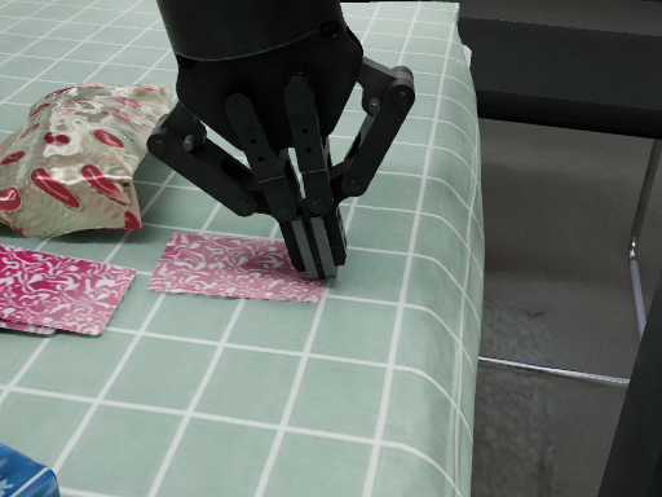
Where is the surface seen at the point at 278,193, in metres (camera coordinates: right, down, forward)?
(-0.024, -0.026, 0.401)

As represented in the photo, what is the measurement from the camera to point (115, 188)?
17.49 inches

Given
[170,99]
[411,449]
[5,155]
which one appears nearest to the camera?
[411,449]

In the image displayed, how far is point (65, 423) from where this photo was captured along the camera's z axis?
34.1 centimetres

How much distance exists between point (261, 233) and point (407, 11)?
0.460m

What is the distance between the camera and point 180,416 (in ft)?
1.136

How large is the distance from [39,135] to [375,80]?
20.9 cm

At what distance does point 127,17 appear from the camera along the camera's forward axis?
2.634 feet

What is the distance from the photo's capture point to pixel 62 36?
747 millimetres

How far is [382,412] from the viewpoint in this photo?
0.353m

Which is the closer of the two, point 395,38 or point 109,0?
point 395,38

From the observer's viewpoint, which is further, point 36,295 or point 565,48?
point 565,48

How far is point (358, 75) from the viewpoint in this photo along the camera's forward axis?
1.227 feet

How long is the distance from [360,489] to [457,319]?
0.142 metres

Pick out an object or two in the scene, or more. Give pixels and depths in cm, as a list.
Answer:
- pink playing card (184, 267): 43.9 cm
- shiny foil package (97, 161): 44.7 cm

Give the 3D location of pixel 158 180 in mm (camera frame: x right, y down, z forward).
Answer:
(-105, -41, 524)

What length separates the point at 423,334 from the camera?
40.0 cm

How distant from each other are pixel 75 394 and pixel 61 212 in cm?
12.8
